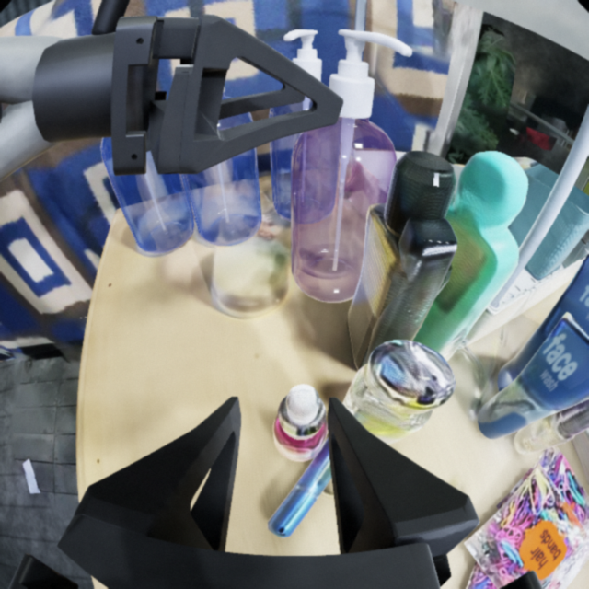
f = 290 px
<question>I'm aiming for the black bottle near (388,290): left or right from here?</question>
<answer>right</answer>
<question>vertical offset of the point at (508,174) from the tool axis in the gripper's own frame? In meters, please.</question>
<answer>up 0.101 meters</answer>
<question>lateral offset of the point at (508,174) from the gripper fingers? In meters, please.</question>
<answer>right 0.099 meters</answer>
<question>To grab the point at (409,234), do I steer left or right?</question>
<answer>right</answer>
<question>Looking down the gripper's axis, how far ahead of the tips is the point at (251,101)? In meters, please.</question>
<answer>about 0.095 meters</answer>
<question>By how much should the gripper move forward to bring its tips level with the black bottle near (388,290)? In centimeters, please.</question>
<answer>about 3.5 centimeters</answer>
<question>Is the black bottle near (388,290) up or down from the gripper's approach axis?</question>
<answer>up</answer>
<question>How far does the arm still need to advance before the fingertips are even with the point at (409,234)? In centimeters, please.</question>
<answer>about 2.7 centimeters</answer>
